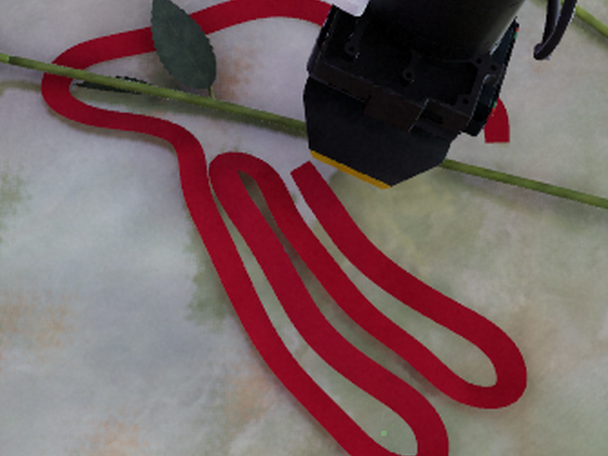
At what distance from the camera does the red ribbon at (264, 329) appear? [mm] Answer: 701 mm.
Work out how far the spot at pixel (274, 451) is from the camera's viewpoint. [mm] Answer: 673 mm.
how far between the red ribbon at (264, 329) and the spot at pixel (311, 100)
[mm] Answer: 93 mm.
